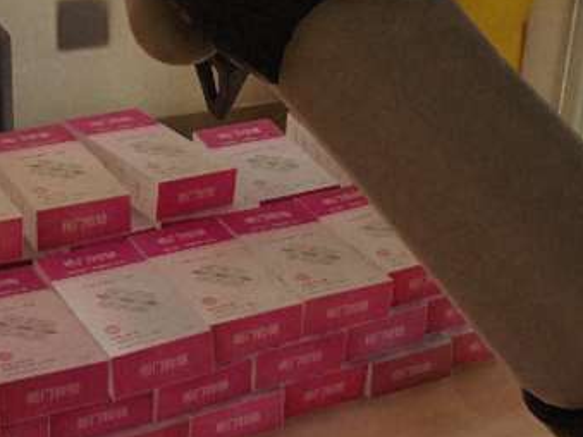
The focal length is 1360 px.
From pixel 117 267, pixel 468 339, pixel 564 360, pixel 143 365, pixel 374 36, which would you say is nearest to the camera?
pixel 374 36

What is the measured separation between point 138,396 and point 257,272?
118 millimetres

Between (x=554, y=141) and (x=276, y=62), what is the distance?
98 mm

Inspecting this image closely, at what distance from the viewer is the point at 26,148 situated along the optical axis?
0.95 m

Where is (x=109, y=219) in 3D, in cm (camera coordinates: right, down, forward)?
(-11.9, 0.0, 89.6)

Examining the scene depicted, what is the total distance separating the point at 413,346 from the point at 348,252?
0.253 ft

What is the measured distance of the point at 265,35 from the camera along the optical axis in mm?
432

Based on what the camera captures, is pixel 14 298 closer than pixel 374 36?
No

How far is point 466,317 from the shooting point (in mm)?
484

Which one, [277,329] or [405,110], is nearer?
[405,110]

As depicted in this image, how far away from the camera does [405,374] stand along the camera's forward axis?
904 millimetres

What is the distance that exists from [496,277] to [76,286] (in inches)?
17.04

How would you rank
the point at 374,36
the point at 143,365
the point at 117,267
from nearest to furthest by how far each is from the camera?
the point at 374,36, the point at 143,365, the point at 117,267

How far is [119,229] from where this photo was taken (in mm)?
904

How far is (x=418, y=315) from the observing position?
0.90 meters

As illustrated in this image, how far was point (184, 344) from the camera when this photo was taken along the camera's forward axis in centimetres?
79.8

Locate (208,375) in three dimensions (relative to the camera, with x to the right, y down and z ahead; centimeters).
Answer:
(-4.9, 9.4, 82.1)

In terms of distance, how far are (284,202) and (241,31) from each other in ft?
1.79

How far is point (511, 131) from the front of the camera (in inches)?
17.50

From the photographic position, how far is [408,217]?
1.499 ft

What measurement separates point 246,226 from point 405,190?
47.6cm

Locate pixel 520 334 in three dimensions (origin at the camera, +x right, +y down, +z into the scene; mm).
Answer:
(79, 40, 467)

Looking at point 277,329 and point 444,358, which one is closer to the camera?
point 277,329
